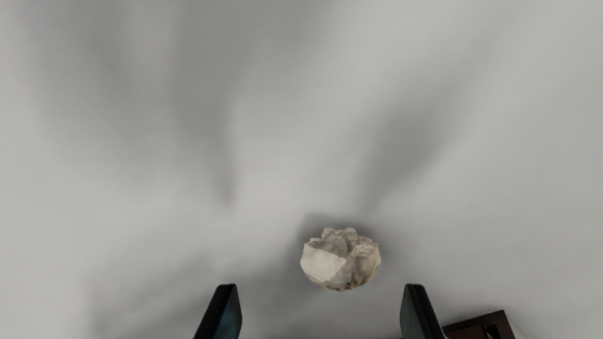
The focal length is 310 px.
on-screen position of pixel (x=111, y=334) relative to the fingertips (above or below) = Below.
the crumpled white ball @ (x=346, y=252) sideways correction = Right by 1.2 cm.
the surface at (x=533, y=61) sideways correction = Right by 7.2 cm.
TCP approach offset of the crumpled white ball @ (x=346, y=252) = 2.6 cm.
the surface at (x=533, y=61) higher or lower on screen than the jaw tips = Higher.
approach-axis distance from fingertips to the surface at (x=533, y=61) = 1.8 cm.
